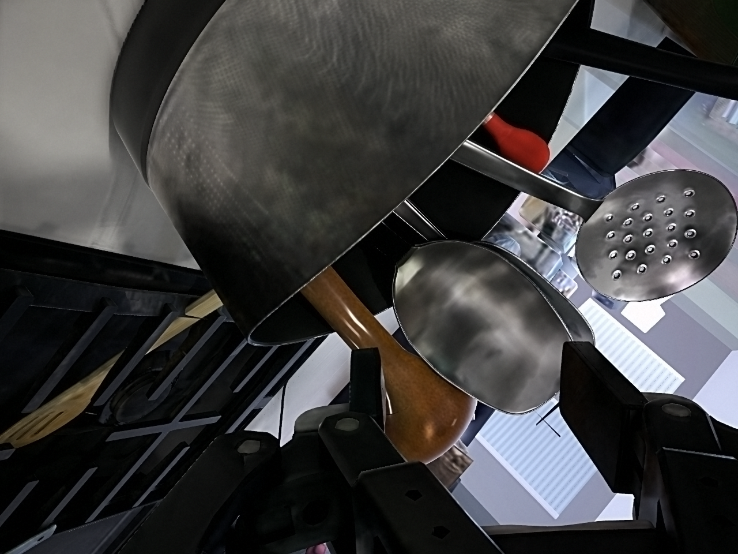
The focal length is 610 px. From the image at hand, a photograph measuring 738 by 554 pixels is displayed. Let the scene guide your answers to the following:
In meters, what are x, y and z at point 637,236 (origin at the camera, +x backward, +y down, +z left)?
(-0.340, -0.023, -0.150)

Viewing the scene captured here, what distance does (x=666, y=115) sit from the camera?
114.5 cm

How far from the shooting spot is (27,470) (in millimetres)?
565

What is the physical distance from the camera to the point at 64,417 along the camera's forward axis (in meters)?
0.513

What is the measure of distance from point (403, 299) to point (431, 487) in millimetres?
221

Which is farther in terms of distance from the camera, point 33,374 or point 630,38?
point 630,38

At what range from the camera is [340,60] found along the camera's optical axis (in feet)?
0.743

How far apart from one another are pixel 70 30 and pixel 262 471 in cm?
23.0

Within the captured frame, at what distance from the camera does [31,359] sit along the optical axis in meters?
0.431

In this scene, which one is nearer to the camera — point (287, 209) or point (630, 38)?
point (287, 209)

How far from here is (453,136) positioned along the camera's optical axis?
0.686 feet

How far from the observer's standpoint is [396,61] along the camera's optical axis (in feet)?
0.725

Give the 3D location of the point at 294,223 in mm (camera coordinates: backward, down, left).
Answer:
(-226, -20, 28)

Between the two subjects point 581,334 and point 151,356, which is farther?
point 151,356

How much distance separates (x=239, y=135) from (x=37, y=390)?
0.760 ft

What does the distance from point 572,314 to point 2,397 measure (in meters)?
0.406

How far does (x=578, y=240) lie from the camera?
0.329 m
